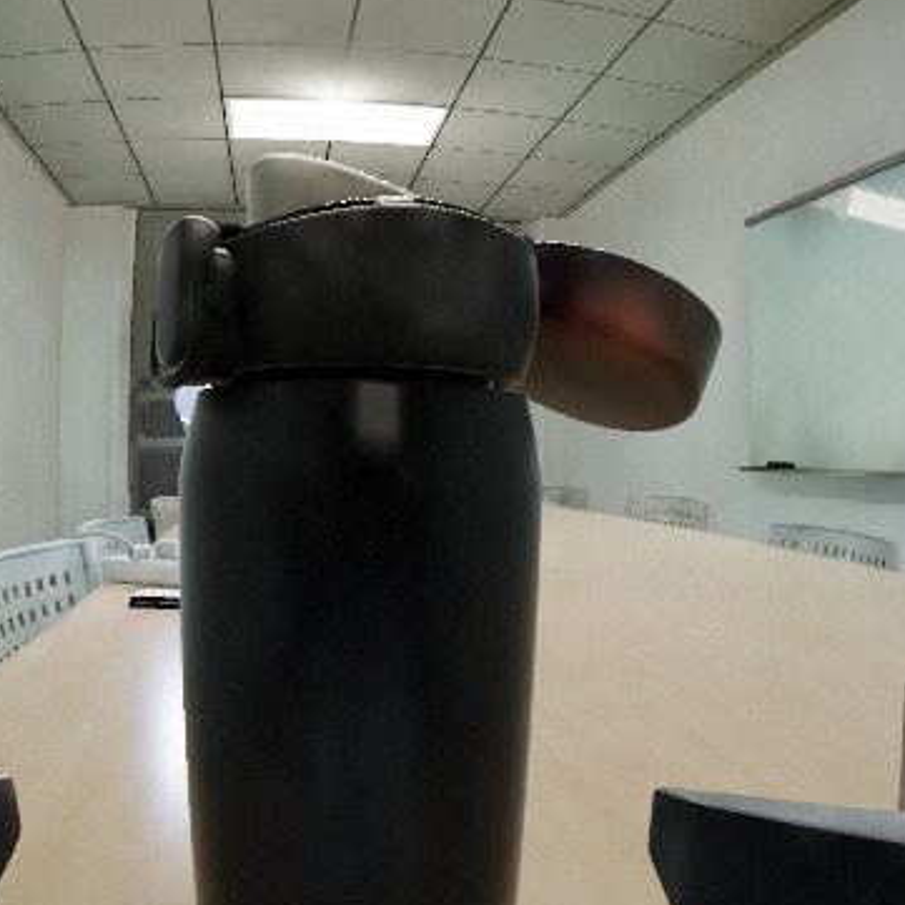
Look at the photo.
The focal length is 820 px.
Question: What is the full left/right, up/down, forward/back move of the jaws toward the spot at pixel 379,648? Reply in plain English.
Answer: 0.6 centimeters to the right, 2.5 centimeters up and 1.3 centimeters forward from the fingertips.

Question: In the wrist camera, up or down from the end effector centerline, how far is the spot at pixel 201,374? Reply in plain English.
Answer: Shift 6.6 centimeters up to line up.

Question: How far forward along the approach axis does the black insulated cup seen at 357,841 sit relative to the gripper's fingertips? Reply in plain English.
Answer: Looks like 1.6 centimeters.

Question: how far in front of the tool tip is the spot at pixel 201,374, along the approach
Reply in plain English.
Answer: Close to 2.0 centimeters.

Question: Side of the spot at pixel 201,374 with respect to the end effector: left or right? Reply in plain English.
Answer: It's left for the spot at pixel 201,374.

